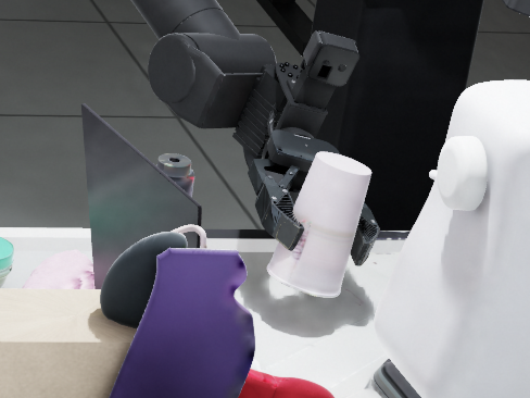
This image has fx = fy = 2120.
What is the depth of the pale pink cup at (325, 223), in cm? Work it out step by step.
Real size: about 13.3 cm
Edges: (299, 291), (352, 158)
Size in the image = sqrt((352 - 299)^2 + (291 - 158)^2) = 143 px
Distance = focal length * real size / size in the image = 2120 * 13.3 / 143 = 197.2 cm
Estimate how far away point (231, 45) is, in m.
2.194
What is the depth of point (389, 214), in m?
2.551
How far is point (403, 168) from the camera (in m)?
2.527
